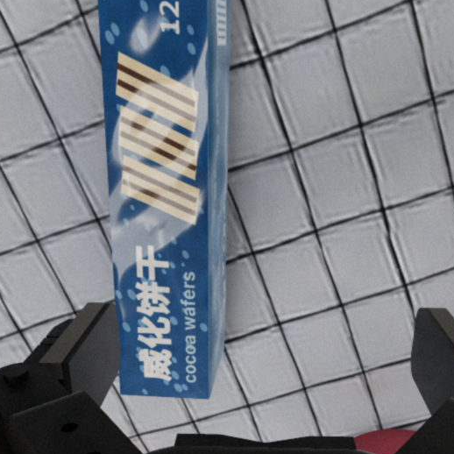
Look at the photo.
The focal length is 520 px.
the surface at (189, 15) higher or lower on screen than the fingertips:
Higher
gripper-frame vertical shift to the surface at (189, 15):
Up: 9.4 centimeters
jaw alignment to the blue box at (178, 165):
Left: 3.9 centimeters, then up: 3.4 centimeters
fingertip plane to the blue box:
9.5 centimeters
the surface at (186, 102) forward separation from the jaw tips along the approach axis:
9.6 centimeters
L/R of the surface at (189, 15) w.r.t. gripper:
Left
